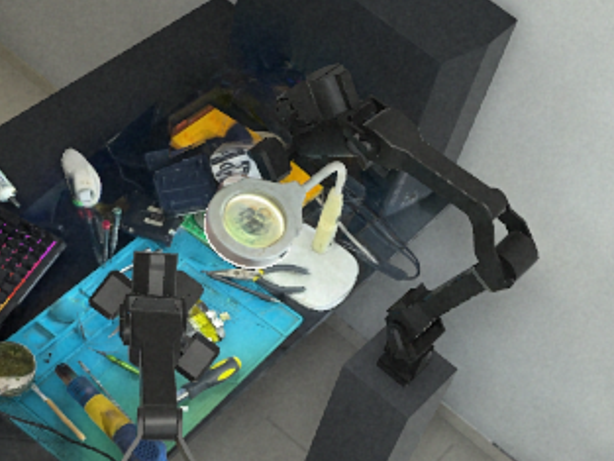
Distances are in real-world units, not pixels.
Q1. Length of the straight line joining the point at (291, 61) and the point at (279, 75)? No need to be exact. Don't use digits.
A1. five centimetres

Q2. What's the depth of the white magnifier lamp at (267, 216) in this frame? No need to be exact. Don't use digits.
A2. one hundred seventy-five centimetres

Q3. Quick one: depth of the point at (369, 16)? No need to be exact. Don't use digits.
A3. one hundred ninety-six centimetres

